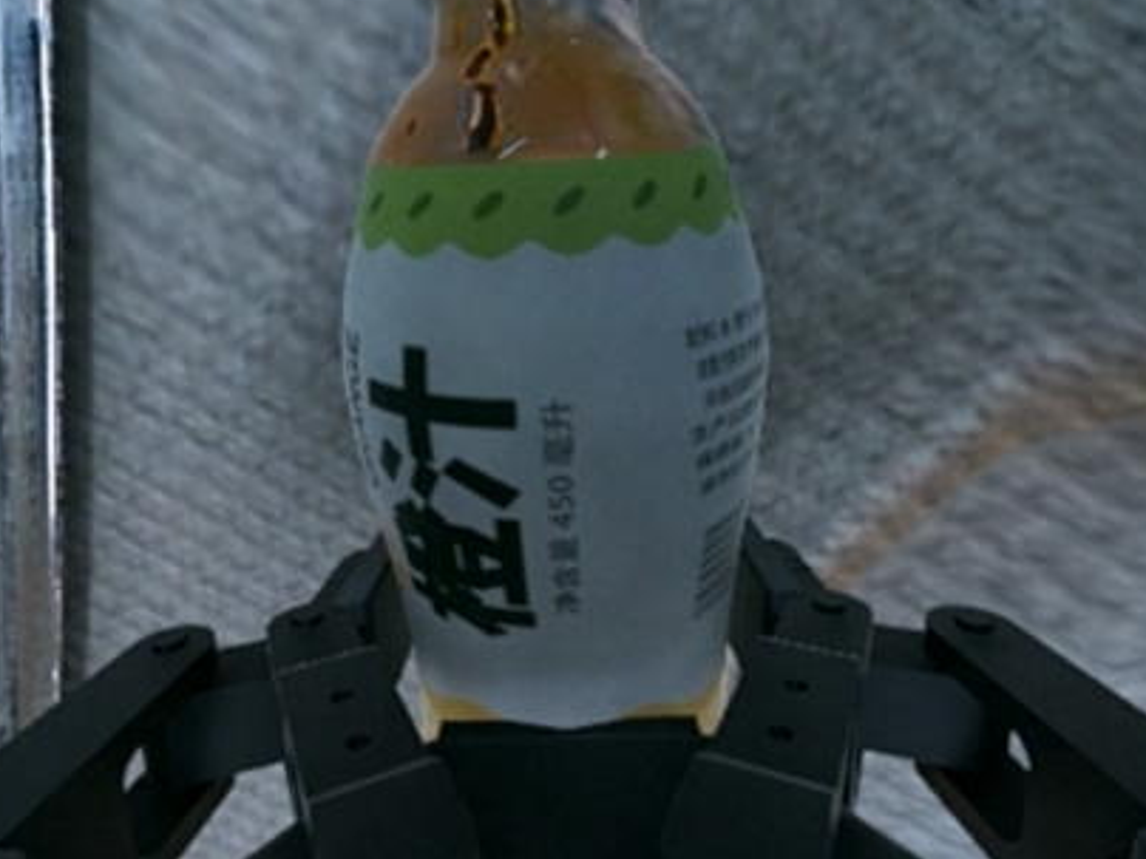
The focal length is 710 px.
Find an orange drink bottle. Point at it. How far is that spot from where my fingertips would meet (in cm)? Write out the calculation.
Where the fingertips would meet: pixel (566, 569), depth ≈ 15.2 cm
Orange drink bottle: pixel (577, 233), depth ≈ 8.5 cm
Forward = object depth - fingertip depth = 8.5 - 15.2 = -6.7 cm
Right of the fingertips ≈ 0.0 cm
Down from the fingertips ≈ -5.5 cm
Total distance = √(forward² + right² + down²) = √((-6.7)² + 0.0² + (-5.5)²) = 8.7 cm
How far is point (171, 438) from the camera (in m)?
0.184
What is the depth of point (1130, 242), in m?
0.164
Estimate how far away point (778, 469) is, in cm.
18.4
